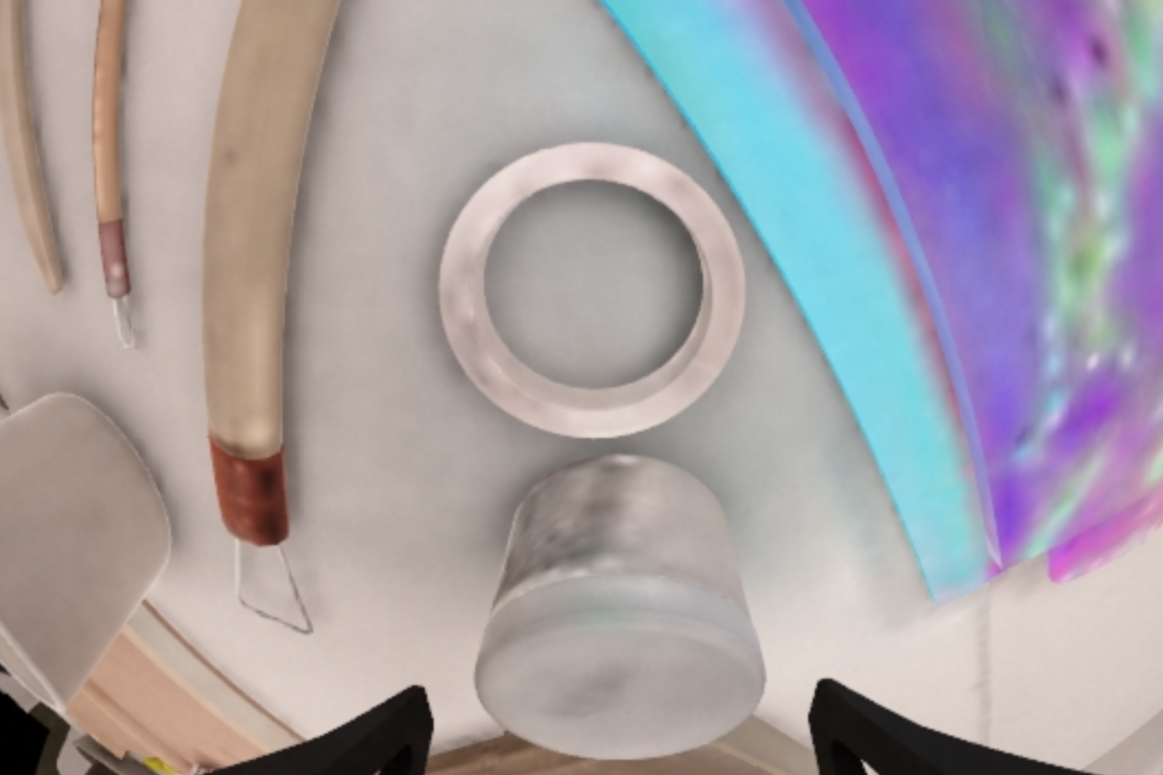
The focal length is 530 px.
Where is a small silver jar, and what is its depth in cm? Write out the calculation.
Location: (590, 500)
Edge pixels: (510, 536), (730, 536)
Size in pixels = 730 − 510 = 220 px
Physical size ≈ 5.1 cm
Distance = focal length × physical size ÷ size in pixels = 530 × 5.1 ÷ 220 = 12.3 cm
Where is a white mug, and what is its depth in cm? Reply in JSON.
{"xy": [64, 590], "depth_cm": 8.4}
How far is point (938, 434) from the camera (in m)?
0.13
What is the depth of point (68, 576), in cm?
8.7
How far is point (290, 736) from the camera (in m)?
0.20
